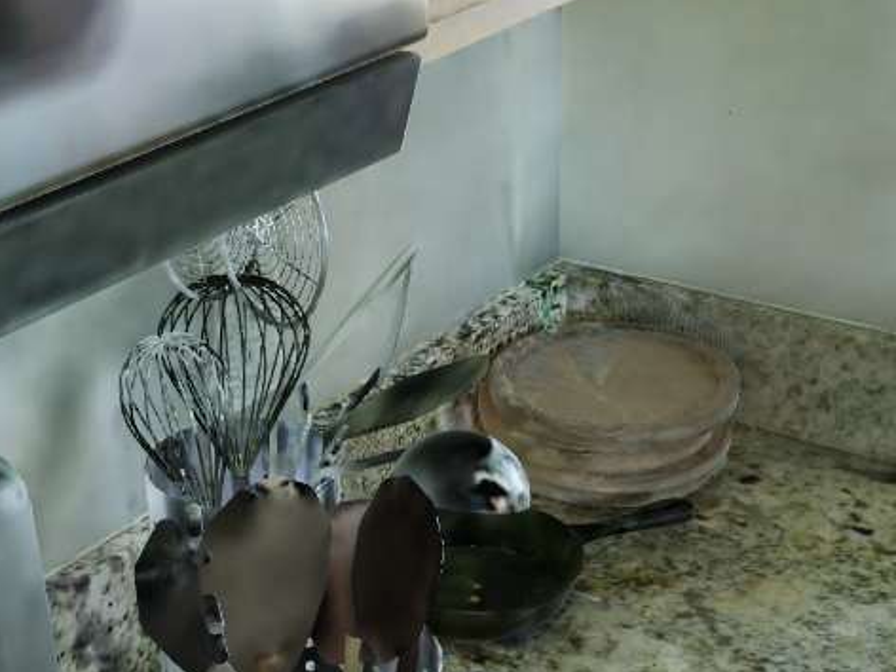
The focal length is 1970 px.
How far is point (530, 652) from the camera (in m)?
1.317
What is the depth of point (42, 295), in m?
0.616
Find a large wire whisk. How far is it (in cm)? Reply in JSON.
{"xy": [242, 469], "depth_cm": 121.6}
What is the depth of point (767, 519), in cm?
146.6
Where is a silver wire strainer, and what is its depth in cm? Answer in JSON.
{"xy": [325, 236], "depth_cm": 123.2}
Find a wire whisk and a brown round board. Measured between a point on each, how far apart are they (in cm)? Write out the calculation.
Wire whisk: pixel (215, 494), depth ≈ 115.5 cm
Brown round board: pixel (634, 371), depth ≈ 154.8 cm
Gap across the image ≈ 32.1 cm
Depth gap = 154.8 - 115.5 = 39.3 cm
Distance = √(gap across the image² + depth gap²) = √(32.1² + 39.3²) = 50.7 cm
